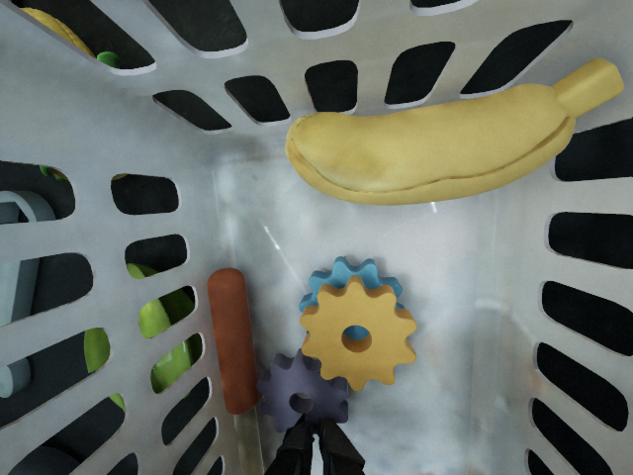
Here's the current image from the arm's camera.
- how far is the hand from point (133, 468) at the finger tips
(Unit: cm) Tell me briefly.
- Straight-line range from the fingertips to point (133, 468): 17.4 centimeters.
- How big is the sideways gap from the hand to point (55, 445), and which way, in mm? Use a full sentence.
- The lateral move that lines the hand up with point (55, 445) is 218 millimeters left.
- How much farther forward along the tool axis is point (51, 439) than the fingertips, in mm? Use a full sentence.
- The fingertips would draw level with point (51, 439) after a forward move of 65 millimeters.
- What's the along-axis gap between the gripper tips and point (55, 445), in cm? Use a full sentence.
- Depth-wise, along the approach, point (55, 445) lies in front of the fingers by 6.5 centimeters.
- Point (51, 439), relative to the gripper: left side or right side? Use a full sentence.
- With the gripper as reference, point (51, 439) sits to the left.
